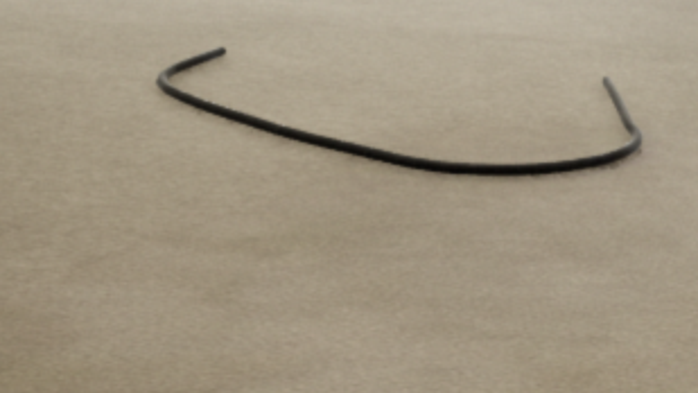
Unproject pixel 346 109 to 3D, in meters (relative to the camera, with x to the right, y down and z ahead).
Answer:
(-0.002, -0.062, 1.204)

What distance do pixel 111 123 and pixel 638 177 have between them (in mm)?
343

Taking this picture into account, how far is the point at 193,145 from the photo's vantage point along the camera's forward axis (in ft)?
3.495

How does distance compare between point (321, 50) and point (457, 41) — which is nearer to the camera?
point (321, 50)

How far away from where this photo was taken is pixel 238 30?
59.54 inches

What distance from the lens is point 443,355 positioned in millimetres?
716

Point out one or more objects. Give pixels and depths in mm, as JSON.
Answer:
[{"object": "cable", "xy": [236, 116], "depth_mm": 1133}]

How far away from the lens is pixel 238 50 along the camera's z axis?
1.410m

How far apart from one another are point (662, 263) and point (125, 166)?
1.073 feet

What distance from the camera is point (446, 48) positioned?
58.67 inches

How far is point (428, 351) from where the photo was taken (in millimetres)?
720

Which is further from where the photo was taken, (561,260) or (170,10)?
(170,10)

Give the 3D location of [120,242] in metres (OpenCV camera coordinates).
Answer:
(-0.113, 0.023, 0.851)

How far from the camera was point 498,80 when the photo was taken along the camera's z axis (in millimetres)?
1355

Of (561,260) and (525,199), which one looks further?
(525,199)

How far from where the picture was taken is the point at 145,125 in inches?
43.84

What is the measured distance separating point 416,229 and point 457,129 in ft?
0.865

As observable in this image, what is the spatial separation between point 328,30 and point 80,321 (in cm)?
85.1
